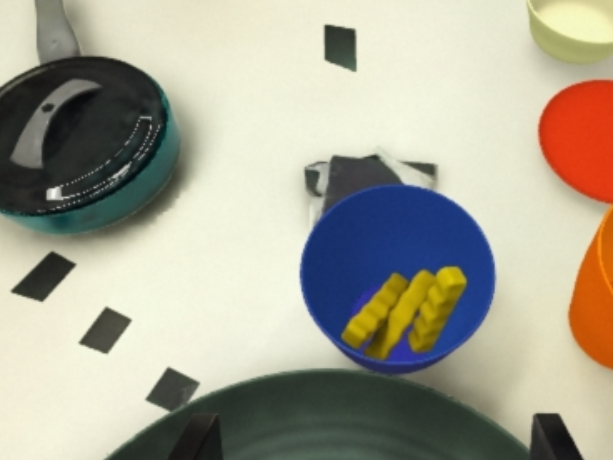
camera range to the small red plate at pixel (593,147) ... 30 cm
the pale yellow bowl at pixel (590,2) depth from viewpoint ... 35 cm
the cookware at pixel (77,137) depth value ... 31 cm
